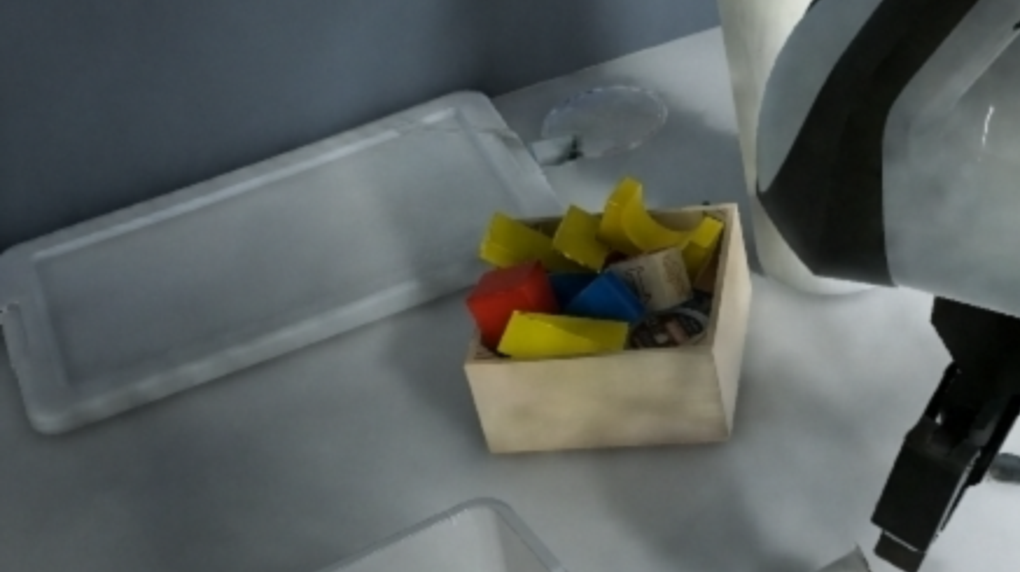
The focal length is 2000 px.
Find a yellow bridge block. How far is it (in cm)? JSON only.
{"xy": [631, 225], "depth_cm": 109.1}
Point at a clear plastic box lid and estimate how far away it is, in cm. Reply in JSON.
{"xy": [92, 283], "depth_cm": 123.7}
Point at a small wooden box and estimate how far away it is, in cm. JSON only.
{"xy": [692, 402], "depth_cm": 103.7}
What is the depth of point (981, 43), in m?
0.53
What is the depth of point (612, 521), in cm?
101.9
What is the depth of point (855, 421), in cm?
105.2
